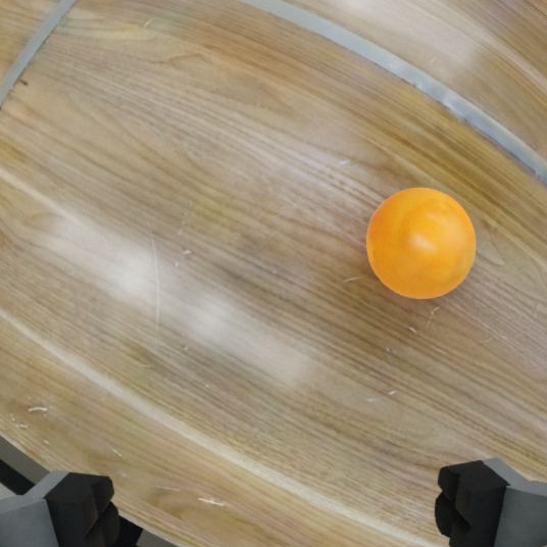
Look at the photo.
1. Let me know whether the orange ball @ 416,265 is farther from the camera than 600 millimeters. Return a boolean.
false
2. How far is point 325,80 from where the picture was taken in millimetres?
309 millimeters
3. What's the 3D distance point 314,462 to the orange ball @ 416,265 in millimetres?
182 millimeters
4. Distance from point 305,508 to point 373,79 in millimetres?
369 millimeters
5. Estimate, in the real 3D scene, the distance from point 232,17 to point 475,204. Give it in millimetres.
263 millimeters
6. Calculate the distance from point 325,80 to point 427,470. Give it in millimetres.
343 millimeters
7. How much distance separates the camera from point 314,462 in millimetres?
305 millimeters
